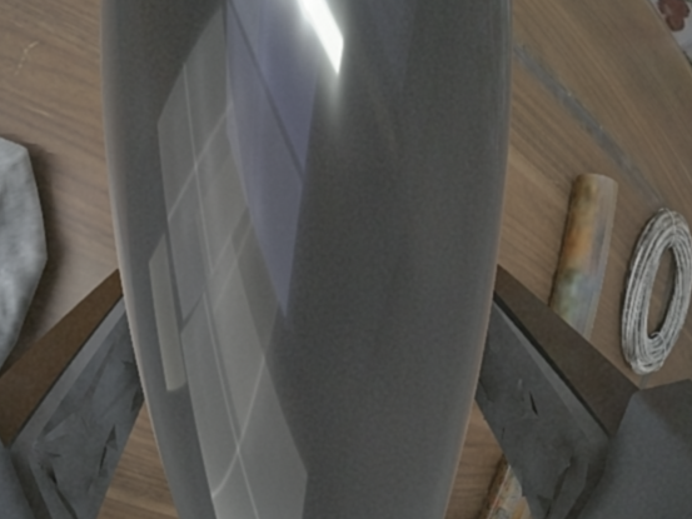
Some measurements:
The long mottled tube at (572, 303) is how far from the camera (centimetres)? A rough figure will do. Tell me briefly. Maybe 30 centimeters.
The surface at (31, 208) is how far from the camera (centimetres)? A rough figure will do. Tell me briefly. Maybe 16 centimeters.
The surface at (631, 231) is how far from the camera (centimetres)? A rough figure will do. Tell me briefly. Maybe 39 centimeters.
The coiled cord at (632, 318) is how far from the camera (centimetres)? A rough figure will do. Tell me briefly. Maybe 37 centimeters.
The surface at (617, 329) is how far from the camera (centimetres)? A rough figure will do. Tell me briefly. Maybe 39 centimeters.
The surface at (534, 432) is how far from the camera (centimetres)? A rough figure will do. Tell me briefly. Maybe 4 centimeters.
